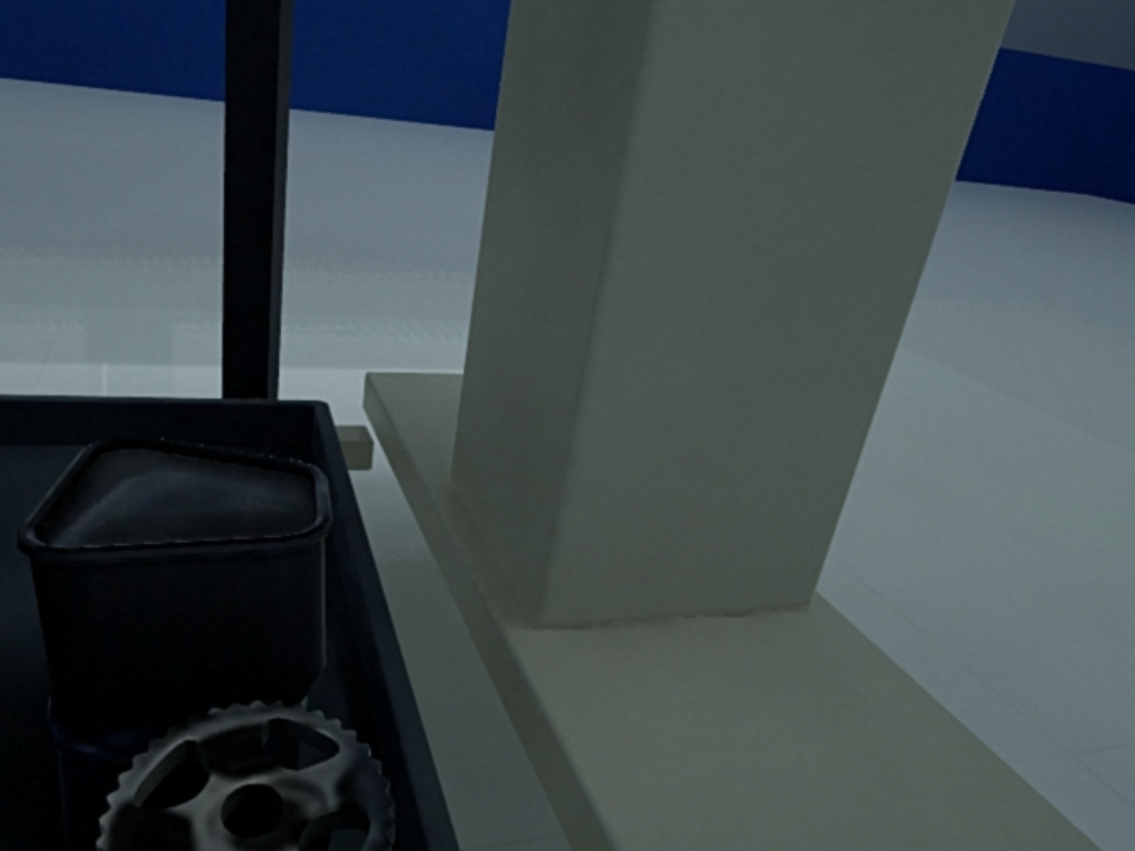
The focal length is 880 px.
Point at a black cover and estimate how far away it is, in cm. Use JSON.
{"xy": [108, 561], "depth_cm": 32.3}
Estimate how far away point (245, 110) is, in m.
0.704
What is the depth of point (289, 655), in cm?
36.5
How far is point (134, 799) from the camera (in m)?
0.287
